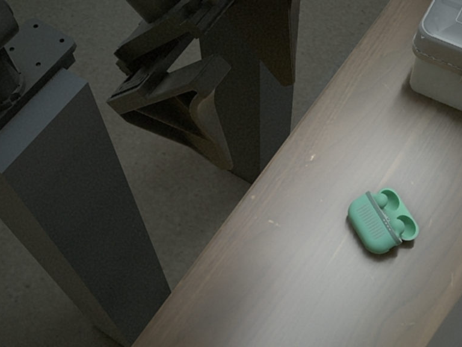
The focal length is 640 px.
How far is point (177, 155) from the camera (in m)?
1.681
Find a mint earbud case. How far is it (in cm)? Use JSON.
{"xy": [360, 208], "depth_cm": 61.7}
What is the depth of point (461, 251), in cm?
61.9
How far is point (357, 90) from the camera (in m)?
0.711
